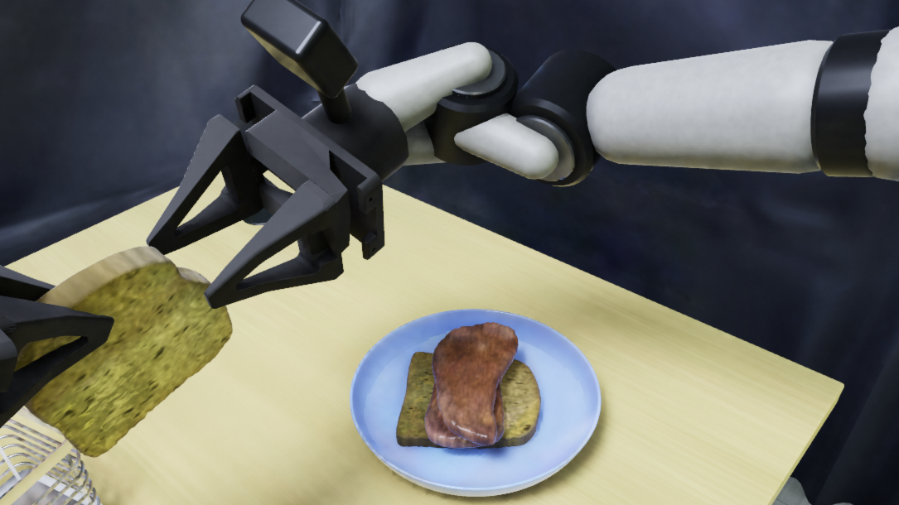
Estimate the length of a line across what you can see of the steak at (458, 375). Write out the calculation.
True size ≈ 5.7 cm
Opposite edges: (432, 369), (497, 385)
Size in pixels = sqrt((497 - 432)^2 + (385 - 369)^2) = 67 px
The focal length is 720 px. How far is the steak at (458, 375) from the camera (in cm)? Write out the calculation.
Depth = focal length * true size / size in pixels = 720 * 5.7 / 67 = 61.3 cm
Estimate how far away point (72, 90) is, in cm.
95.7
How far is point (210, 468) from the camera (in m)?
0.59
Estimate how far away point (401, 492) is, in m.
0.57
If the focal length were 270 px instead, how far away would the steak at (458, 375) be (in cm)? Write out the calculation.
Depth = focal length * true size / size in pixels = 270 * 5.7 / 67 = 23.0 cm
